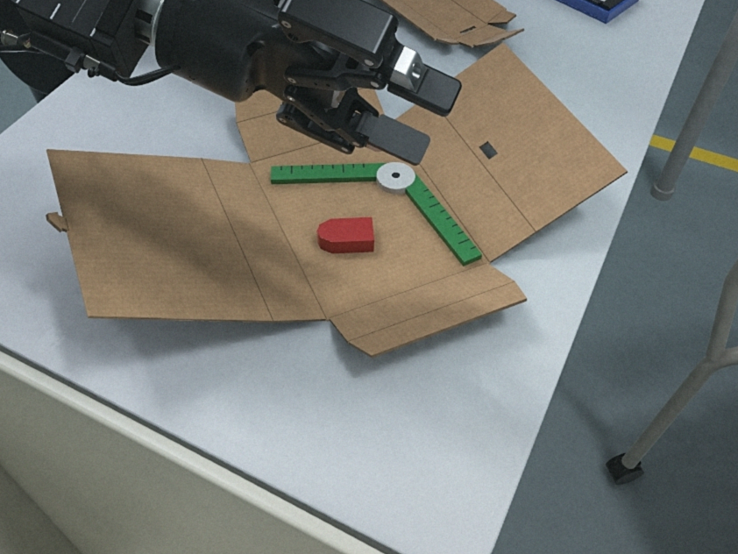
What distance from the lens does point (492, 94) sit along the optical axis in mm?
707

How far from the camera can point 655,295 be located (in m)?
1.56

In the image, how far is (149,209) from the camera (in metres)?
0.59

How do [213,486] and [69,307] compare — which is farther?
[69,307]

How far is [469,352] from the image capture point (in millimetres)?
576

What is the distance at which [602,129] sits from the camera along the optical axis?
2.457 ft

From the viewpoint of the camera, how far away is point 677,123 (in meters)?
1.92

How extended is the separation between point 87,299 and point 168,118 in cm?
31.6

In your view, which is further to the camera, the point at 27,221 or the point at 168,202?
the point at 27,221

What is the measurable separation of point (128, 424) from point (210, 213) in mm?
196

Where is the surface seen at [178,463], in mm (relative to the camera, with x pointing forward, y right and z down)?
(506, -137, 134)

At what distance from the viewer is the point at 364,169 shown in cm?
69.1

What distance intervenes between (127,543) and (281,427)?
386 millimetres

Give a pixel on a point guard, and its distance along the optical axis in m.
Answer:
(358, 237), 0.624 m

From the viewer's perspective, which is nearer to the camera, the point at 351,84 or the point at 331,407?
the point at 351,84

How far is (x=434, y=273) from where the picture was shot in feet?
2.04

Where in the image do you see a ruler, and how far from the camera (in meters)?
[434, 210], 0.659 meters

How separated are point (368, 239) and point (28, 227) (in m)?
0.32

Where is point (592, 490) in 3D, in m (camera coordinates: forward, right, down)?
(1.287, 0.398, 0.382)

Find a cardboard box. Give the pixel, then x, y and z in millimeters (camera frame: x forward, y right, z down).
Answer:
[452,2], at (888, 103, -339)
